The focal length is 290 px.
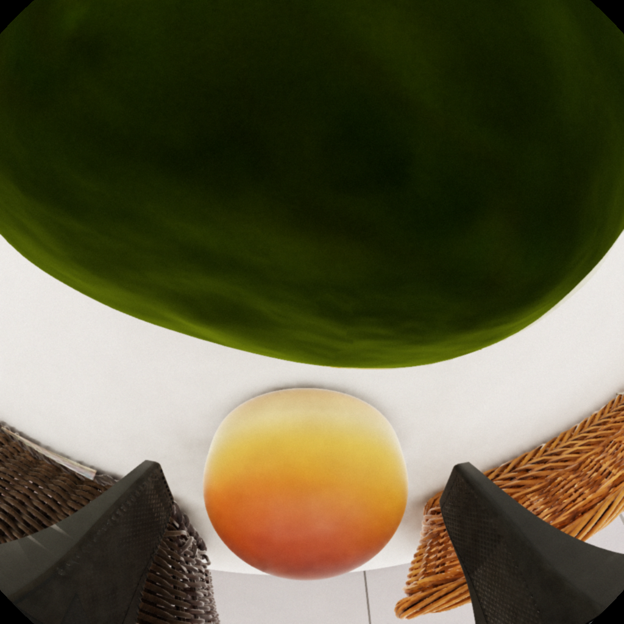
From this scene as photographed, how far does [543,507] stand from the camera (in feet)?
0.273

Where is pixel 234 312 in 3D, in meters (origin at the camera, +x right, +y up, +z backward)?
(-0.009, 0.000, -0.033)

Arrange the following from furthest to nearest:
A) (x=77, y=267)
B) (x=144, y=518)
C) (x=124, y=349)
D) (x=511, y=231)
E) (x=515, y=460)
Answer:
(x=515, y=460) > (x=124, y=349) > (x=144, y=518) > (x=511, y=231) > (x=77, y=267)

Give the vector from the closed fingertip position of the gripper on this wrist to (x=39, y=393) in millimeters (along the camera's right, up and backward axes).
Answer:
(-142, 17, -20)

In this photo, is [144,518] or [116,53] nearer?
[116,53]

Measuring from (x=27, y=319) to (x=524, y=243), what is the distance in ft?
0.531

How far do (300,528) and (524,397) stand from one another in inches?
4.38

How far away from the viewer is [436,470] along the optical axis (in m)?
0.125

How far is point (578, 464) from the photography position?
0.095m

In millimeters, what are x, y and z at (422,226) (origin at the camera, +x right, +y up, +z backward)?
(23, 18, -56)

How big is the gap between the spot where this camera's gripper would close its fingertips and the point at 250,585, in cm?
34.4

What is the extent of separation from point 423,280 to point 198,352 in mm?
69

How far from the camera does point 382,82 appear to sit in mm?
47

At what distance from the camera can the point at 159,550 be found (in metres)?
0.098

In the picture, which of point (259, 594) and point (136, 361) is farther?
point (259, 594)

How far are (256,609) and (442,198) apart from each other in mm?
434

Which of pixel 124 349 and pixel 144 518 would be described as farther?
pixel 124 349

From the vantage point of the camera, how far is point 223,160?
53 mm

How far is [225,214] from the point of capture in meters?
0.052

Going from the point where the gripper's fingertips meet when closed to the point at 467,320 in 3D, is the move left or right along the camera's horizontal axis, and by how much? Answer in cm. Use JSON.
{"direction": "right", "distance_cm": 2.4}

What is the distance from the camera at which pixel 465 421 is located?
0.106 metres

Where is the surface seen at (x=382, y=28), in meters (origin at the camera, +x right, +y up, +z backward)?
(0.014, 0.056, -0.036)

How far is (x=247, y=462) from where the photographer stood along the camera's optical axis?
6.3 cm

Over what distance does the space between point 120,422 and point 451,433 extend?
149mm

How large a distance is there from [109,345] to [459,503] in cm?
12.8

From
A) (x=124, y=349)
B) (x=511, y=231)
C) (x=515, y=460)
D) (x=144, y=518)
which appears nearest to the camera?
(x=511, y=231)

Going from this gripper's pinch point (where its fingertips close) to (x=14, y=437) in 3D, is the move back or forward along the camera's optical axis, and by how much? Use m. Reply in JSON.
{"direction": "forward", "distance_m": 0.034}
